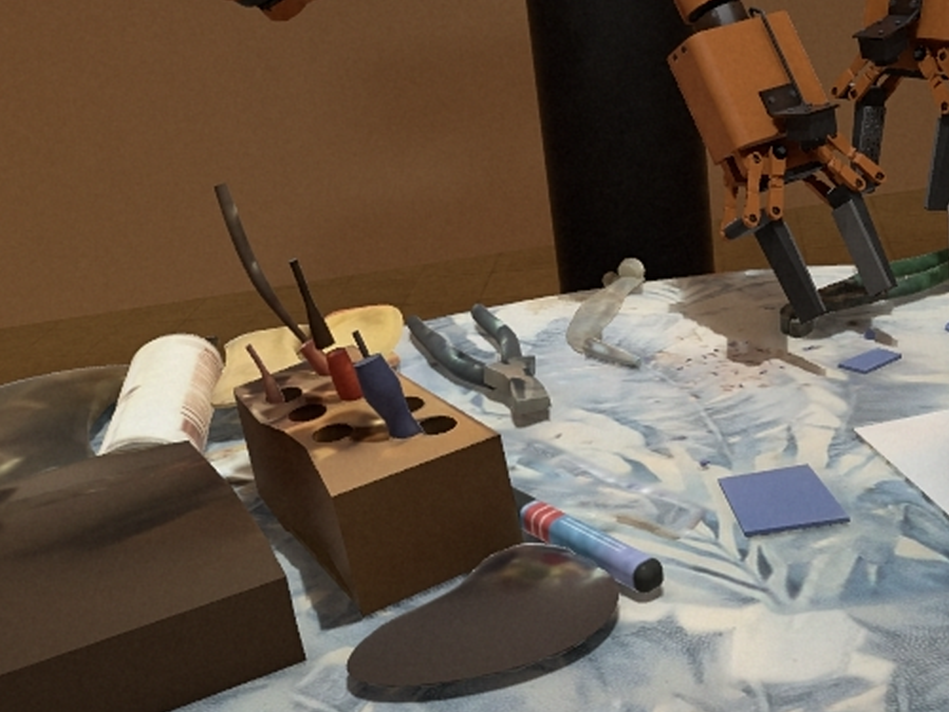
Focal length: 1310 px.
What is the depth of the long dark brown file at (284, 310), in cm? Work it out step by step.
Actual size ≈ 12.6 cm
Edges: (214, 191), (322, 375)
Size in pixels = sqrt((322 - 214)^2 + (375 - 191)^2) = 213 px
Depth = focal length * actual size / size in pixels = 1310 * 12.6 / 213 = 77.5 cm
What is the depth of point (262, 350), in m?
0.945
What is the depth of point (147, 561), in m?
0.658
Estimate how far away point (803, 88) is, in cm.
86.7
